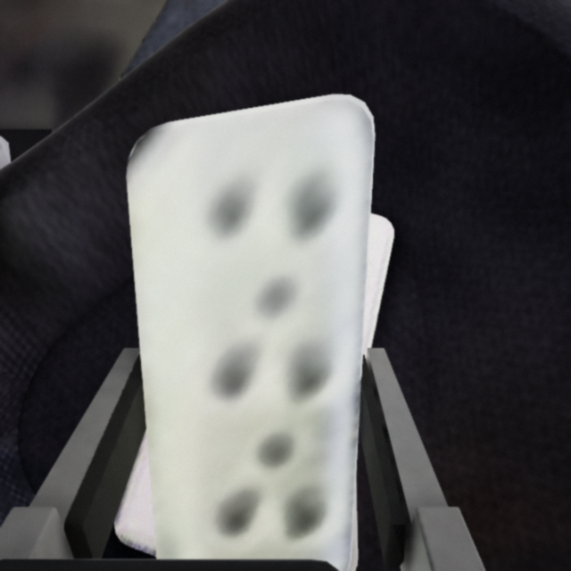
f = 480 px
lens-to-white rectangular block at (x=221, y=344) distance: 10.3 centimeters
the surface at (x=518, y=127) observed depth: 17.9 centimeters
the surface at (x=387, y=489)/the surface at (x=409, y=70) closer to camera: The surface at (x=387, y=489)
d(the surface at (x=164, y=102), the white rectangular block at (x=221, y=344)): 12.2 centimeters
closer to viewer the surface at (x=164, y=102) vs the surface at (x=335, y=484): The surface at (x=335, y=484)
